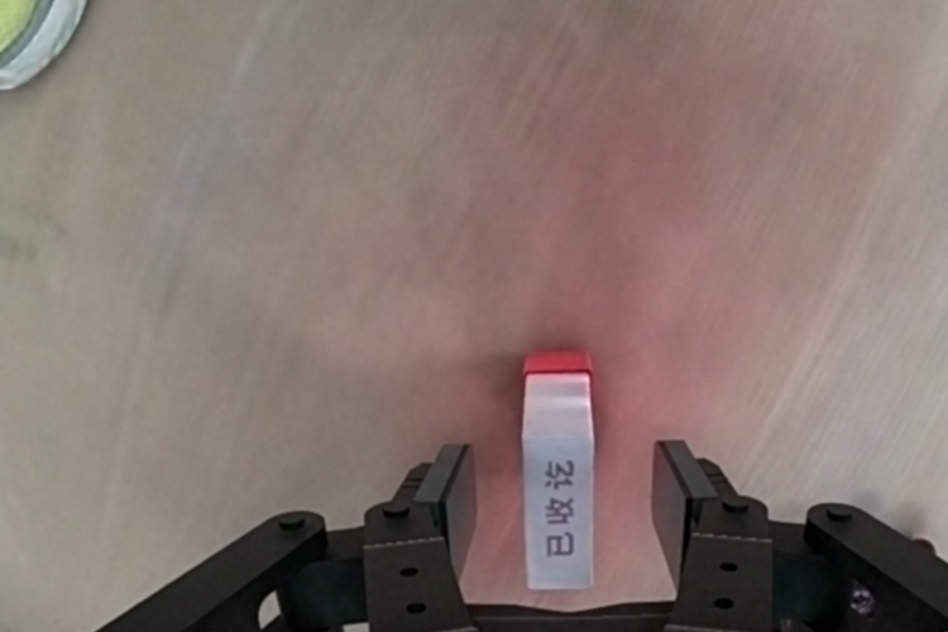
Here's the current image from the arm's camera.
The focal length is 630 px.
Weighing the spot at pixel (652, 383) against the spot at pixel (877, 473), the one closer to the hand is the spot at pixel (652, 383).
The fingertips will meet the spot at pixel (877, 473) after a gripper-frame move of 0.105 m right, 0.013 m down and 0.037 m forward.
